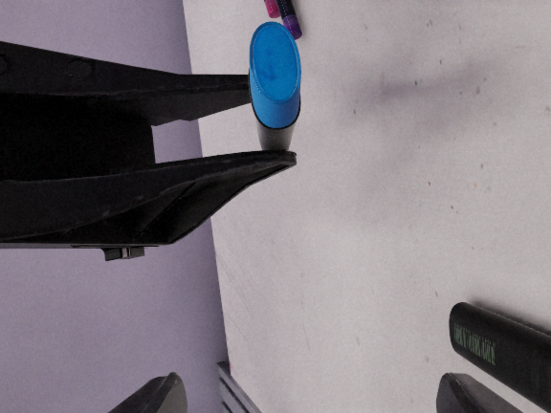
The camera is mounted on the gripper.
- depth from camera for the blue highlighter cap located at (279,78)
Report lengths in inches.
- Approximately 8.8 inches.
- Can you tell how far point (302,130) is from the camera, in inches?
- Approximately 19.5 inches.
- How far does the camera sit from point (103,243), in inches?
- Approximately 12.2 inches.
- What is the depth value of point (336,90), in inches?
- Approximately 17.1 inches.
